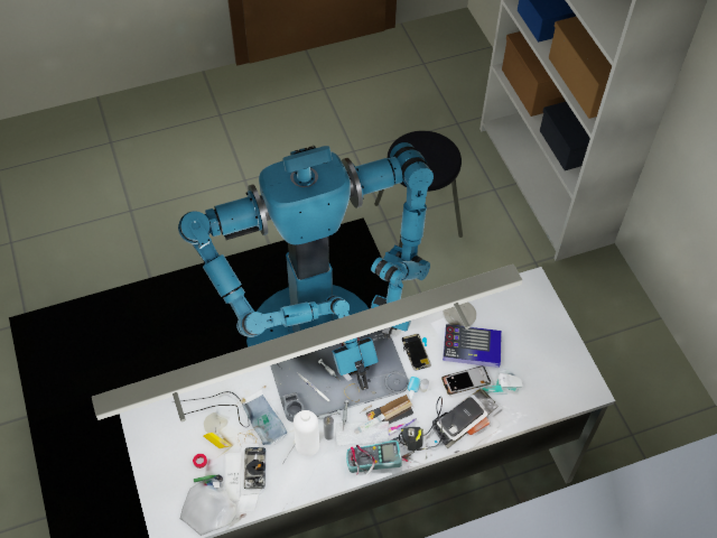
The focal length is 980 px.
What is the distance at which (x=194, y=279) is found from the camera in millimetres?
4634

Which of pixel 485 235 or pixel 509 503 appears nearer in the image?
pixel 509 503

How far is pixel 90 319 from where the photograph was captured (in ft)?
14.773

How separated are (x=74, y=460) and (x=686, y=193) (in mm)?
2769

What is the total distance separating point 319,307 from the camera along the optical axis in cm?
338.6

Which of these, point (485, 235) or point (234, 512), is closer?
point (234, 512)

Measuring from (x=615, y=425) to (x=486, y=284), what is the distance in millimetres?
1869

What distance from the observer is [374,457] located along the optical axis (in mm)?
3285

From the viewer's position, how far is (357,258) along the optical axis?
4713 mm

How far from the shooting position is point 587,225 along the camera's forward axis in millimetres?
4557

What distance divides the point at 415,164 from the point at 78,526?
2005mm

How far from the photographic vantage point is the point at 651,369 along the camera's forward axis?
173.07 inches

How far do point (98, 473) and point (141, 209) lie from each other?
1.391 m

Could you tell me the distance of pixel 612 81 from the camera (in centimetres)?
373.9

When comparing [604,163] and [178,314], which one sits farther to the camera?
[178,314]

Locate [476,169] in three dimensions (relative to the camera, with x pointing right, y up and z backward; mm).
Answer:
(605, 508, -5041)

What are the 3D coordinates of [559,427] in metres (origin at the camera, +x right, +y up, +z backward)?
(0.741, -0.584, -3.628)
